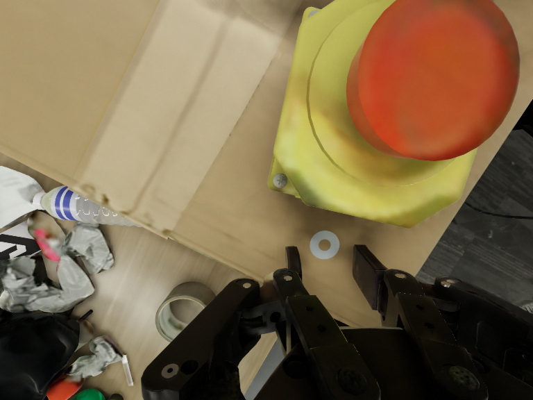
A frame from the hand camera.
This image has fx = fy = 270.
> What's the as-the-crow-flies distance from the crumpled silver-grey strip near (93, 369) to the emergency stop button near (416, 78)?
614 millimetres
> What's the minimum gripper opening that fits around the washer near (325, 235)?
19 millimetres
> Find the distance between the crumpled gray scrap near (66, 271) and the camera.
439 millimetres
